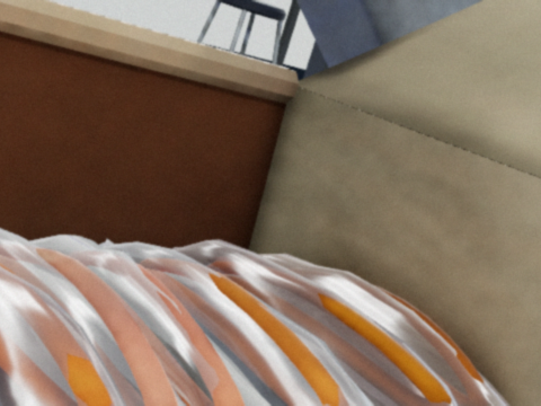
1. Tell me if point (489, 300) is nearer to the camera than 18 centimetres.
nope
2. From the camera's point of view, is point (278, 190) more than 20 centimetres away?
yep
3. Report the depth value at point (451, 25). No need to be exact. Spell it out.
thirty-three centimetres
